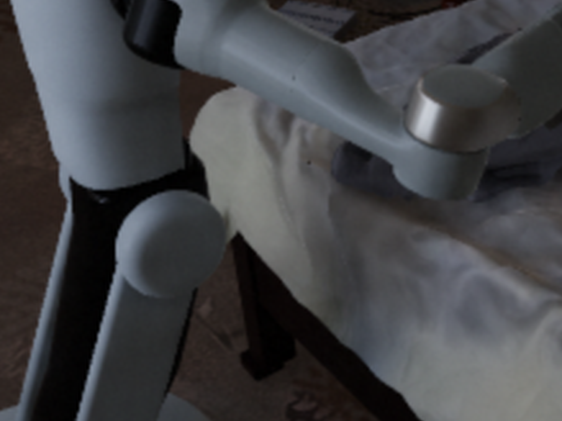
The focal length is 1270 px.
Distance from camera: which is greater, pixel (291,191) or pixel (211,414)? Answer: Pixel (211,414) is deeper.
What distance separates pixel (332,170) from the camera? Answer: Depth: 1.97 metres.
Could you work out the distance between pixel (332,170) and pixel (291,191)? Answer: 0.12 metres or so.
How far is pixel (522,121) from where the picture was taken? Answer: Roughly 1.34 metres from the viewpoint.
Do you think pixel (152,34) or pixel (265,211) is closer to the camera? Answer: pixel (152,34)
Next, the distance between pixel (522,121) and pixel (109,368). Answer: 0.70 metres or so.
How far are pixel (211,414) and pixel (265,211) from each other? Answer: Roughly 0.48 metres.
What's the camera depth reading for pixel (109,368)? Answer: Pixel (109,368) sits about 1.76 metres away.
